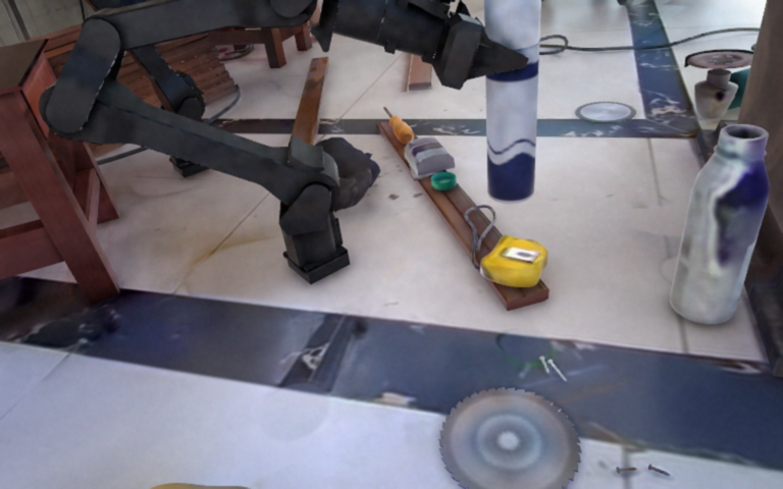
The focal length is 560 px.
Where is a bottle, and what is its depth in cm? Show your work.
Position in the image: (723, 257)
Endpoints: (698, 321), (747, 124)
Apparent span = sqrt((747 - 698)^2 + (321 - 124)^2) = 203 px
Physical span ≈ 19.9 cm
Depth = focal length * physical span / apparent span = 560 * 19.9 / 203 = 54.9 cm
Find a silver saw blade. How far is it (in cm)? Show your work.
Position in the image: (489, 455)
Endpoints: (441, 438), (578, 438)
Apparent span = 578 - 441 = 137 px
Physical span ≈ 11.7 cm
Depth = focal length * physical span / apparent span = 560 * 11.7 / 137 = 47.8 cm
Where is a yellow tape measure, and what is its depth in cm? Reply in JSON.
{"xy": [518, 260], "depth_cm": 63.2}
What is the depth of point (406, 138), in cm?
98.5
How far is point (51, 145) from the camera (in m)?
1.093
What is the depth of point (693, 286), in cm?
55.4
